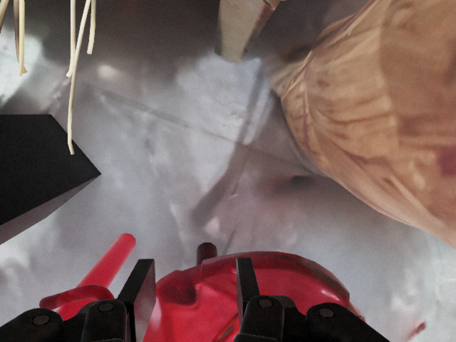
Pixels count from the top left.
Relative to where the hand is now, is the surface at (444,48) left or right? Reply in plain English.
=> Compared with the jaws, the surface at (444,48) is off to the right.
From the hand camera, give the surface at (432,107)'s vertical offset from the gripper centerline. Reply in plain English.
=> In the tool frame, the surface at (432,107)'s up/down displacement from the approach line is 7.7 cm up.
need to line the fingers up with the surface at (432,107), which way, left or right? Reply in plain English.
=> Relative to the end effector, the surface at (432,107) falls on the right.
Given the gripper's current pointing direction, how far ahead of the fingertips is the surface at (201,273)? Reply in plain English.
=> The along-axis distance from the fingertips to the surface at (201,273) works out to 29.1 cm.
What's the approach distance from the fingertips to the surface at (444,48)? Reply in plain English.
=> The forward offset of the surface at (444,48) from the gripper's fingertips along the gripper's pointing direction is 3.1 cm.
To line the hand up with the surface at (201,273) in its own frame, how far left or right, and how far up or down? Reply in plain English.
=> The sideways and vertical offset from the gripper's axis to the surface at (201,273) is 1.4 cm left and 14.4 cm down.
